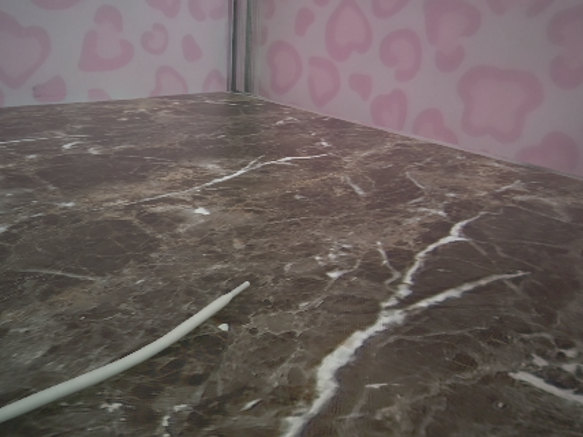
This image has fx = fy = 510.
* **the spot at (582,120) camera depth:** 0.47m
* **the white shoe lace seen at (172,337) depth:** 0.19m
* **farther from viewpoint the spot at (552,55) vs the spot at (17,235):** The spot at (552,55)
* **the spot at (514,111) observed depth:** 0.52m
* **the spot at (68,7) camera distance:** 0.58m
